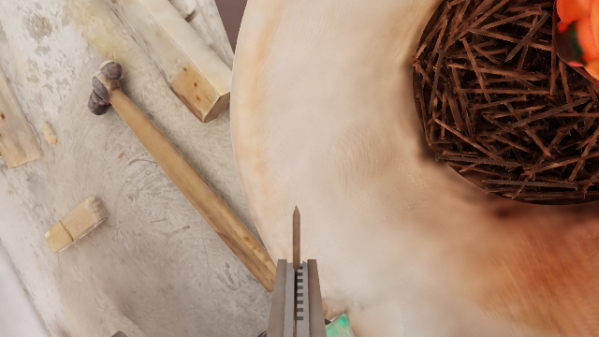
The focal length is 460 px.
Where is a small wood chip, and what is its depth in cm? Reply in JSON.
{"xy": [49, 128], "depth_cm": 66.5}
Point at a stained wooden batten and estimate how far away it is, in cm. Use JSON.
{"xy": [192, 56], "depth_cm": 44.9}
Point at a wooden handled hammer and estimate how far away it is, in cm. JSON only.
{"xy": [150, 139], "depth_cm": 54.1}
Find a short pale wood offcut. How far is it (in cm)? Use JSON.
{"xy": [61, 238], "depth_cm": 73.6}
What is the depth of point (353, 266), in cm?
27.1
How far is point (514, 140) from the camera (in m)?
0.33
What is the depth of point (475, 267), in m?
0.31
